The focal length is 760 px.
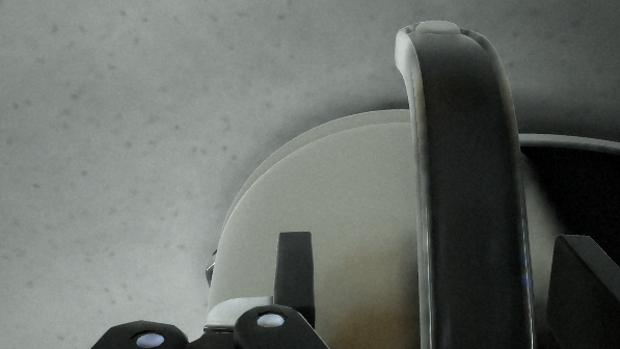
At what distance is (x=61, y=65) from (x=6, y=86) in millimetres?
26

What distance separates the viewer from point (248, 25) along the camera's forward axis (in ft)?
0.984

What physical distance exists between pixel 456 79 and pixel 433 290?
0.166 feet

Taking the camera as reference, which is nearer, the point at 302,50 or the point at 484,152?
the point at 484,152

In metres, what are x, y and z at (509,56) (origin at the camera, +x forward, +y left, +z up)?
(0.305, -0.079, 0.047)

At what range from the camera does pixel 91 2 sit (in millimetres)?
296

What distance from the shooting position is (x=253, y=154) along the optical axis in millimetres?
327

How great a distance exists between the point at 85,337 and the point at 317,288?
19.5 centimetres

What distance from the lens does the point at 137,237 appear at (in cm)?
34.8

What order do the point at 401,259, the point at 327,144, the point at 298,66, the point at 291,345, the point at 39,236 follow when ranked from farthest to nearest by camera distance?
1. the point at 39,236
2. the point at 298,66
3. the point at 327,144
4. the point at 401,259
5. the point at 291,345

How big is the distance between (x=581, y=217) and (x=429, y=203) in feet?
0.634

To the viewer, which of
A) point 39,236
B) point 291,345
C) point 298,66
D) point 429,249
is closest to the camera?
point 291,345

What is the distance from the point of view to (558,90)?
31.2cm

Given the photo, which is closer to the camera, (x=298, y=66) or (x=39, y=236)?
(x=298, y=66)

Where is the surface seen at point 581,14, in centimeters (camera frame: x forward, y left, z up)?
(29.7, -10.4, 6.2)

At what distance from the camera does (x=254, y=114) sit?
318 mm

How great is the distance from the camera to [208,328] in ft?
0.423

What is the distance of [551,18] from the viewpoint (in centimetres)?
29.8

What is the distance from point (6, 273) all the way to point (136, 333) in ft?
0.888

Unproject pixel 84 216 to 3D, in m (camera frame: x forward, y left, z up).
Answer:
(0.343, 0.102, -0.019)

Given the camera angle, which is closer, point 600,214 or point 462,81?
point 462,81

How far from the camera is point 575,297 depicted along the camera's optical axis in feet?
0.503

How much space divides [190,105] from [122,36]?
0.128 feet
